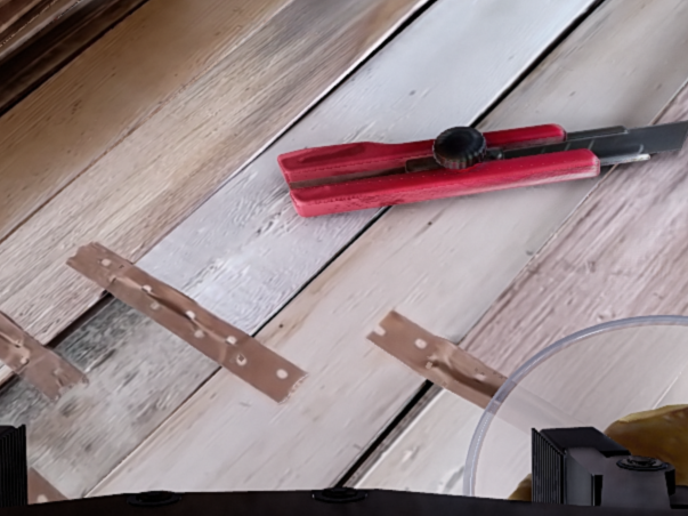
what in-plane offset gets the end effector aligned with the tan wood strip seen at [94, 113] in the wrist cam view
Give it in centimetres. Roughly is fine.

Left: 12 cm; up: 10 cm.

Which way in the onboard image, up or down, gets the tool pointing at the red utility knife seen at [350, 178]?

Up.

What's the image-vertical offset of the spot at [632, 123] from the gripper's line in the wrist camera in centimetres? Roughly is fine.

Up: 8 cm.

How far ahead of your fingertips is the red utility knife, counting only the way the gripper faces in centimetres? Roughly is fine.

~32 cm.

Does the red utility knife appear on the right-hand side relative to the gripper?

Yes.

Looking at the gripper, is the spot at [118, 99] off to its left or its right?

Left.

